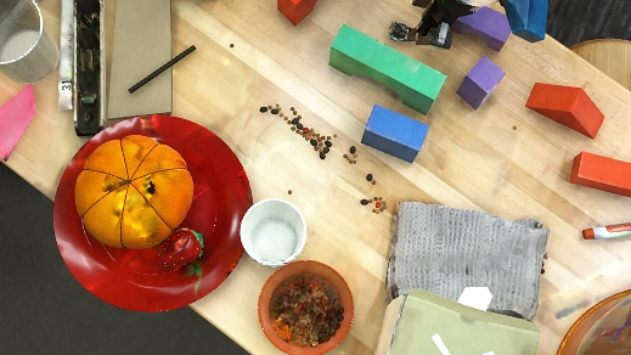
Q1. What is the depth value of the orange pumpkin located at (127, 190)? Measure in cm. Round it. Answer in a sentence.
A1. The orange pumpkin located at (127, 190) has a depth from the camera of 103 cm.

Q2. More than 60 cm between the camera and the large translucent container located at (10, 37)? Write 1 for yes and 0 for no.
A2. 1

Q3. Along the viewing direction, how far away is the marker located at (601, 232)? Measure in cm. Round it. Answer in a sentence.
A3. Looking through the camera, the marker located at (601, 232) is about 113 cm away.

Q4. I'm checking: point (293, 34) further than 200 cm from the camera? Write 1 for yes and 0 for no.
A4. 0

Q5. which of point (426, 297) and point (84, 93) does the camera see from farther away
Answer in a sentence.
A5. Given point (426, 297) and point (84, 93), the farther one from the lens is point (84, 93).

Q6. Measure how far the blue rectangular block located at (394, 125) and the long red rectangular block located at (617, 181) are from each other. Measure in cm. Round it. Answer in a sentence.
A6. The 3D distance between the blue rectangular block located at (394, 125) and the long red rectangular block located at (617, 181) comes to 30 cm.

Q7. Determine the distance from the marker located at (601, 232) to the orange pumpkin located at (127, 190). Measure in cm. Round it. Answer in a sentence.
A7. A straight line from the marker located at (601, 232) to the orange pumpkin located at (127, 190) would be 61 cm long.

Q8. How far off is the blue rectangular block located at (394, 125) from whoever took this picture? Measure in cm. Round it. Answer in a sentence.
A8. The blue rectangular block located at (394, 125) is at a depth of 109 cm.

